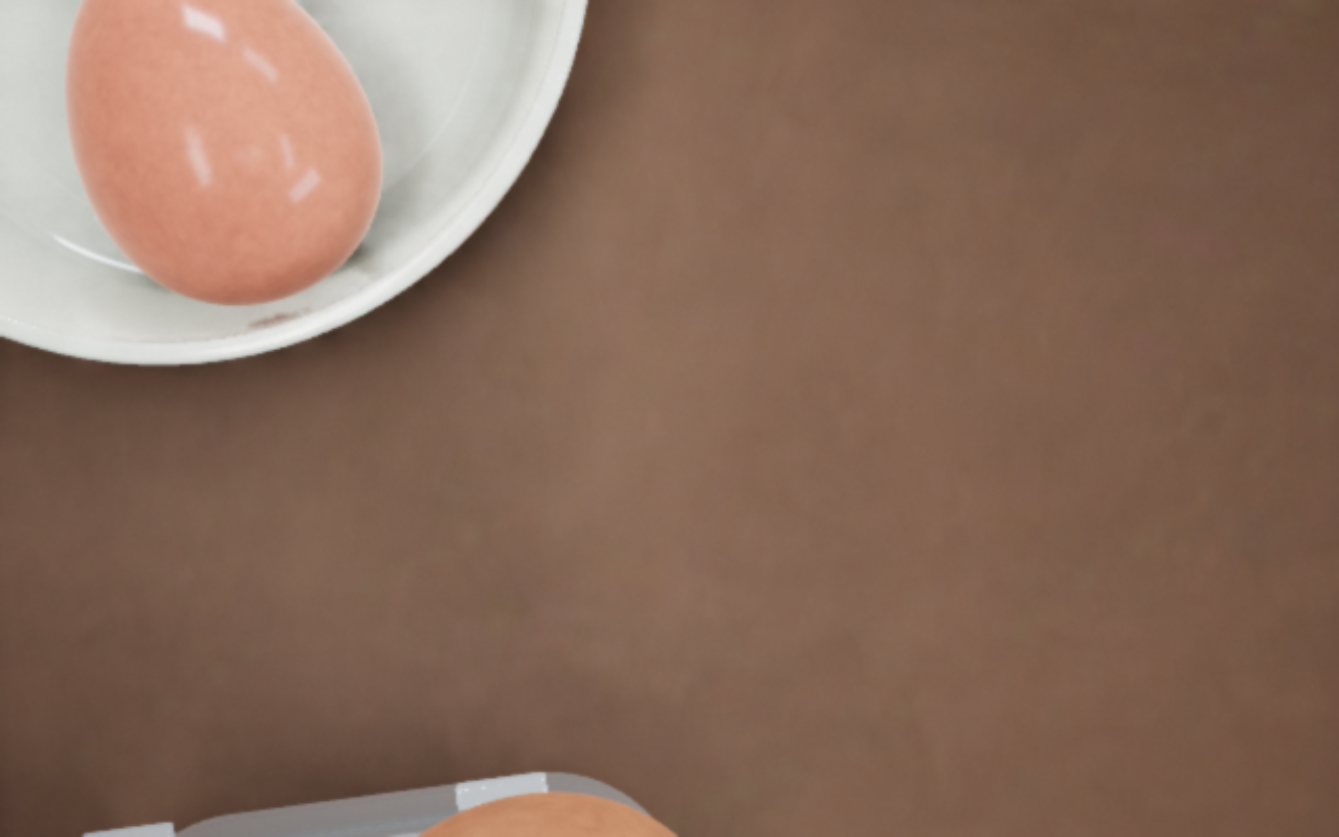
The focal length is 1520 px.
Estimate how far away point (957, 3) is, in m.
0.242
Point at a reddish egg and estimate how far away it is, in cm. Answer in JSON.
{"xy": [247, 210], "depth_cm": 20.2}
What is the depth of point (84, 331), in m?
0.211
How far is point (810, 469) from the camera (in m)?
0.248
